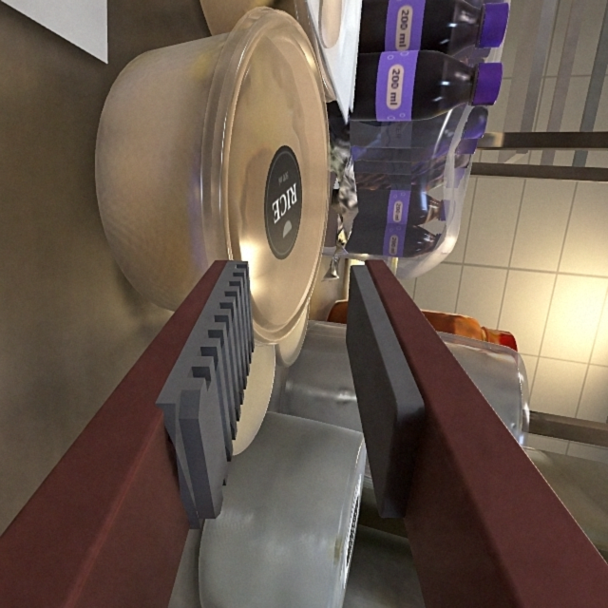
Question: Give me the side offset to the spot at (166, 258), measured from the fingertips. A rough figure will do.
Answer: left 2 inches

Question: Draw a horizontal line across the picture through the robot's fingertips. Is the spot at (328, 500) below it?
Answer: yes

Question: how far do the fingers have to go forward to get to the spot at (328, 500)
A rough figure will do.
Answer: 4 inches

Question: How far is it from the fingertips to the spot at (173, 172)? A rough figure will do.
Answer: 3 inches

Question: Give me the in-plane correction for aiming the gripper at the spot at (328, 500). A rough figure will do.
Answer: right 1 inch, down 8 inches

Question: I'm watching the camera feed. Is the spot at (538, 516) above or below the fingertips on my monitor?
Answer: below

